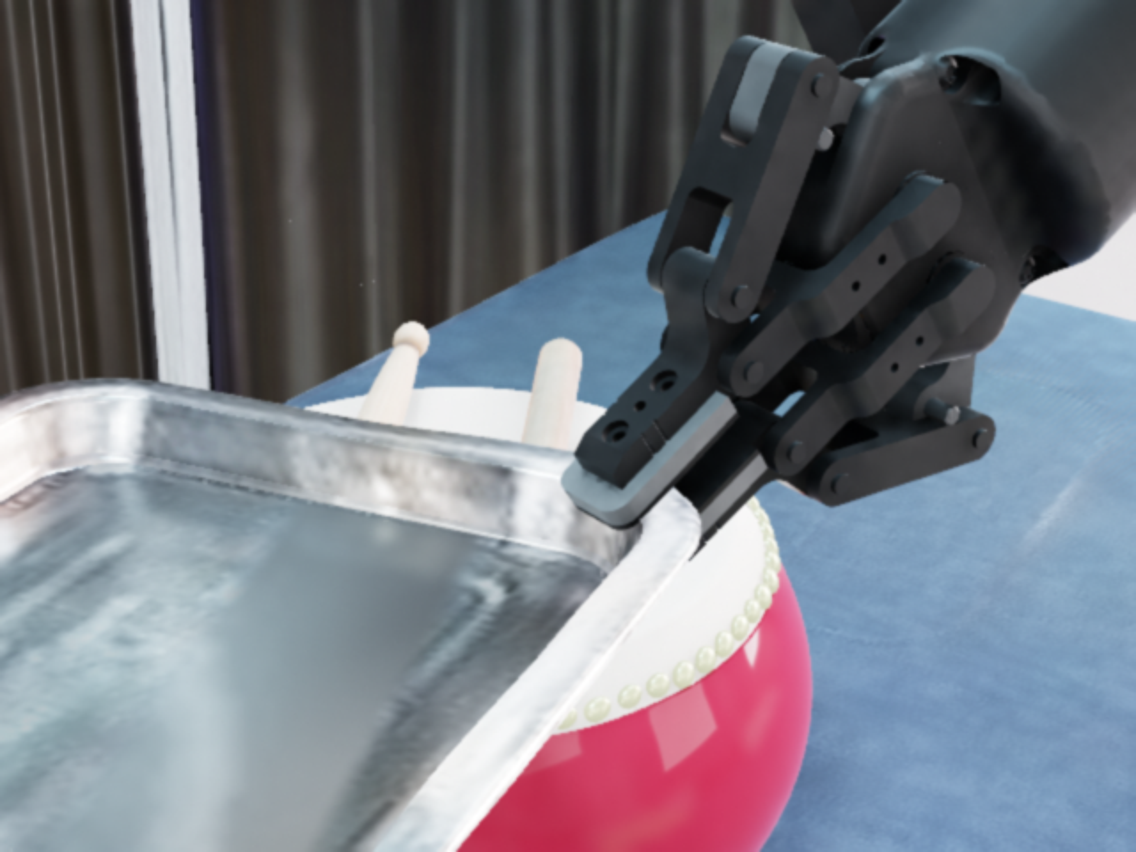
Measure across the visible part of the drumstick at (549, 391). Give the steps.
Physical size ≈ 1.5 cm
Edges: (532, 389), (576, 396)
Size in the image = √((576 − 532)² + (396 − 389)²) = 45 px
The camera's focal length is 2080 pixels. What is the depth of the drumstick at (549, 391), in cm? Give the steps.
Distance = focal length × physical size / size in the image = 2080 × 1.5 / 45 = 69.3 cm
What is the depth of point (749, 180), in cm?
44.1
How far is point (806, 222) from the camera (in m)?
0.464
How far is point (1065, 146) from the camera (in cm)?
46.2
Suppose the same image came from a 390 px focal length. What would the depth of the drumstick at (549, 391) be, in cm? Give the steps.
Distance = focal length × physical size / size in the image = 390 × 1.5 / 45 = 13.0 cm
